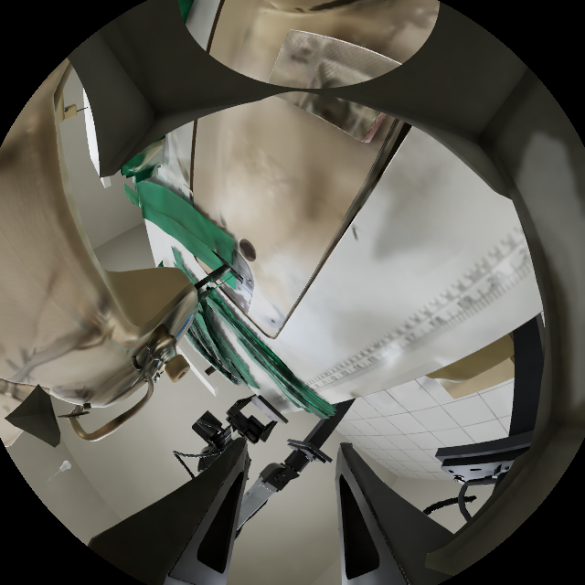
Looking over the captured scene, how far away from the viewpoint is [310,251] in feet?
0.552

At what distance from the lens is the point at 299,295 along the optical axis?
0.677ft

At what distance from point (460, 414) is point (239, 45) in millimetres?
1760

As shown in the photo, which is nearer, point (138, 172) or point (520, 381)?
point (520, 381)

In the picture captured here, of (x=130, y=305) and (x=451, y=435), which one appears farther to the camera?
(x=451, y=435)

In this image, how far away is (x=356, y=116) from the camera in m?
0.081

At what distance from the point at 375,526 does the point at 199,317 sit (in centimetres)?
41.3

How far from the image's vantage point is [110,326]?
0.094 metres

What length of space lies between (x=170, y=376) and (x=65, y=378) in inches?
3.19

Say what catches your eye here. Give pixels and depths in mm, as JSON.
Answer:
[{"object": "long green strip", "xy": [165, 204], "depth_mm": 280}]

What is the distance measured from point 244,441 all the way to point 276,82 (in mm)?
184

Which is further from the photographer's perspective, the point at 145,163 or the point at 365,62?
the point at 145,163

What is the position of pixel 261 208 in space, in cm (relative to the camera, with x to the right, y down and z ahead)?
(-2.5, -6.9, 17.6)

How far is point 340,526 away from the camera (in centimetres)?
5.2

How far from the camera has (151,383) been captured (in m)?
0.160

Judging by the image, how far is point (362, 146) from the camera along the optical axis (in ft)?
0.326

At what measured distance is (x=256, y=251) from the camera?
0.213 metres

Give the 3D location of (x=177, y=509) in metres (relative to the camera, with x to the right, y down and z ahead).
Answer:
(-0.028, 0.054, 0.032)
